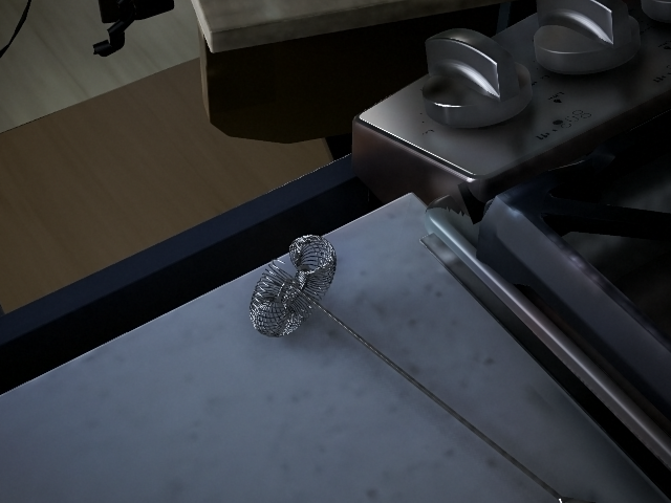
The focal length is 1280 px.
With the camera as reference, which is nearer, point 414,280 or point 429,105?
point 414,280

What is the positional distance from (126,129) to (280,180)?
26.1 cm

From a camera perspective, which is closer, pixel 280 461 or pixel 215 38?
pixel 280 461

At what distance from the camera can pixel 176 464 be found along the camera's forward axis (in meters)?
0.488

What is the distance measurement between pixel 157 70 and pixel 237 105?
3.482 ft

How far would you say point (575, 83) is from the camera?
0.607m

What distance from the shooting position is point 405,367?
518mm

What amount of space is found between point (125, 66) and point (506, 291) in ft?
5.218

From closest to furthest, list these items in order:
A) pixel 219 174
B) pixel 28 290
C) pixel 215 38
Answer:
pixel 215 38, pixel 28 290, pixel 219 174

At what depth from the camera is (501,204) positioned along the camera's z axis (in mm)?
520

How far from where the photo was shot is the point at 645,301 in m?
0.580

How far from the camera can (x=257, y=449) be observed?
0.492 meters

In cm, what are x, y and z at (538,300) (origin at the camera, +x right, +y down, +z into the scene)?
(8.5, 2.0, 53.3)

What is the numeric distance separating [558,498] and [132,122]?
1.564 meters

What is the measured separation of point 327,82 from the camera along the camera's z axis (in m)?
1.014

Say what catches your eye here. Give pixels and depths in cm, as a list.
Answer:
- steel whisk [297,292]: 52.5 cm
- range knob [455,59]: 59.2 cm

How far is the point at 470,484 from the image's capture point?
0.481 m

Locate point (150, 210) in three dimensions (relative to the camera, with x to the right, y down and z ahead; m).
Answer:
(-0.264, -0.059, 1.827)
